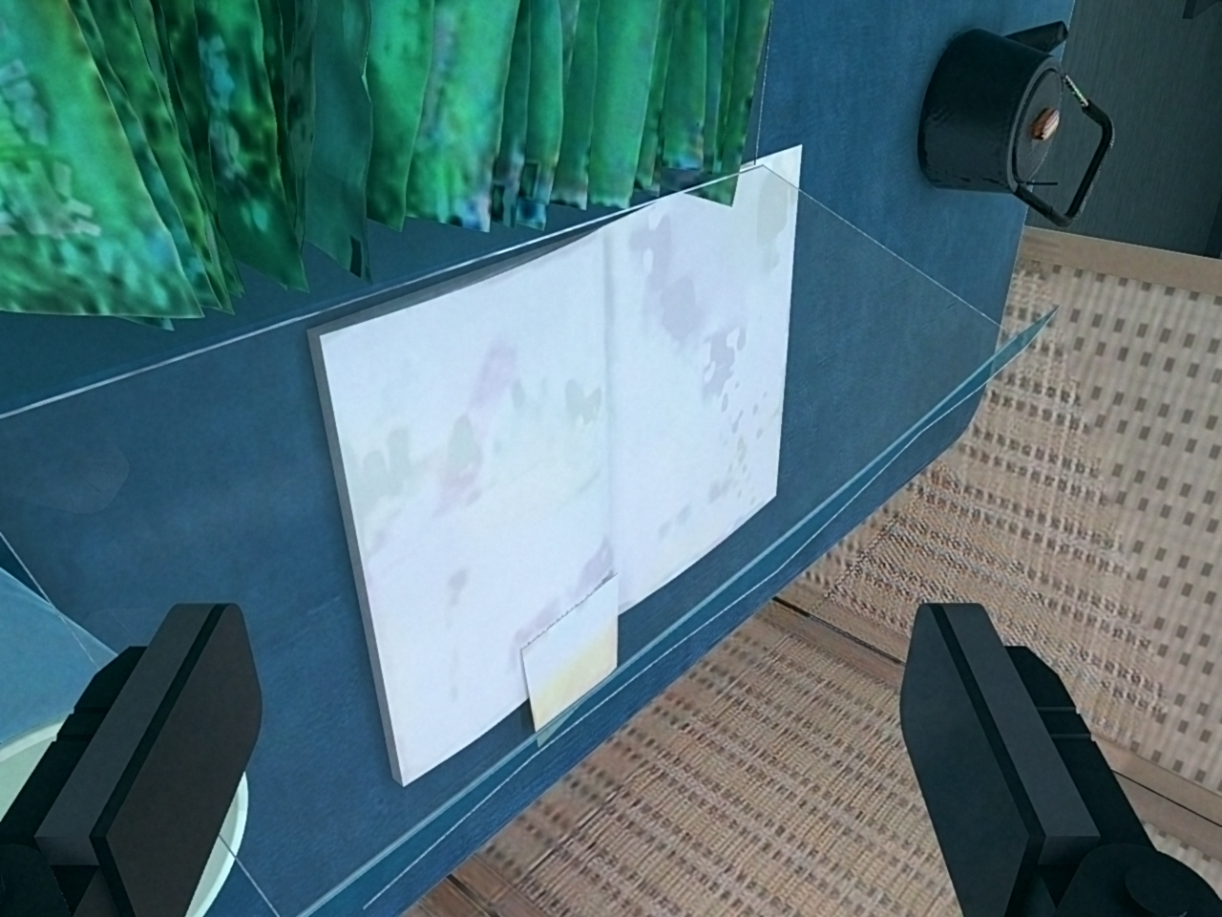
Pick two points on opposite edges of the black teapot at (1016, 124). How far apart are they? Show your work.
Physical size ≈ 10.7 cm
Edges: (995, 192), (1050, 22)
Size in pixels = sqrt((1050 - 995)^2 + (192 - 22)^2) = 179 px
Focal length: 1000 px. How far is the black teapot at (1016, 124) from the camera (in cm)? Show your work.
Depth = focal length * physical size / size in pixels = 1000 * 10.7 / 179 = 59.8 cm
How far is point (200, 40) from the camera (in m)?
0.188
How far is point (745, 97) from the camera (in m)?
0.305
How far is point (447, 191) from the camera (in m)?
0.244
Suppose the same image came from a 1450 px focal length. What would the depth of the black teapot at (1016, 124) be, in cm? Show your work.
Depth = focal length * physical size / size in pixels = 1450 * 10.7 / 179 = 86.7 cm
